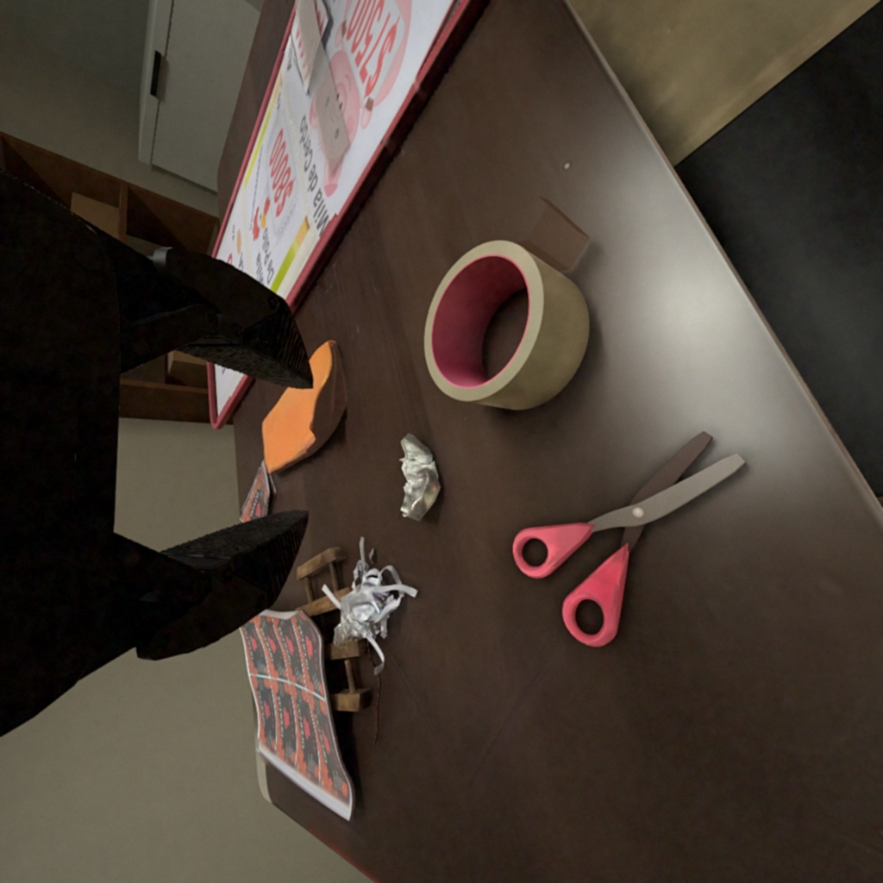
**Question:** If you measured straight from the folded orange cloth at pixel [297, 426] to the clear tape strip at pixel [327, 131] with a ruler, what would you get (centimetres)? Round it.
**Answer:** Approximately 36 centimetres.

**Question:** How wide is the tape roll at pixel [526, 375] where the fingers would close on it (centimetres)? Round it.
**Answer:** Approximately 12 centimetres.

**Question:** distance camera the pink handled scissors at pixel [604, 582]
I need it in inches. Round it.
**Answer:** Approximately 8 inches.

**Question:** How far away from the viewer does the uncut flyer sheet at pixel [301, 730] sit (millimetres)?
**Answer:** Approximately 473 millimetres.

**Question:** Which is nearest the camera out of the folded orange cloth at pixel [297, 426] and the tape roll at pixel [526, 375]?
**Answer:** The tape roll.

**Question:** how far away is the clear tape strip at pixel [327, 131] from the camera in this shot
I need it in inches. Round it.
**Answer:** Approximately 18 inches.

